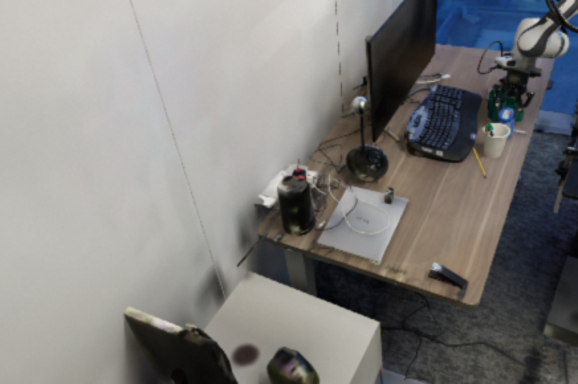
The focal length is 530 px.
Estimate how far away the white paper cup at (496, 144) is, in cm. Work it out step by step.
Actual size ≈ 12.6 cm
Edge pixels: (496, 123), (496, 157)
Size in pixels = 157 - 123 = 34 px
Depth = focal length × actual size / size in pixels = 530 × 12.6 / 34 = 196.4 cm
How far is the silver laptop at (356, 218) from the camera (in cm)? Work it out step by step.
Actual size ≈ 21.8 cm
Edge pixels: (335, 209), (392, 235)
Size in pixels = √((392 - 335)² + (235 - 209)²) = 63 px
Depth = focal length × actual size / size in pixels = 530 × 21.8 / 63 = 183.4 cm
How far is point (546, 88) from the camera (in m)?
2.309
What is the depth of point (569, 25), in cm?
163.3
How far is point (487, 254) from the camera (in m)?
1.651
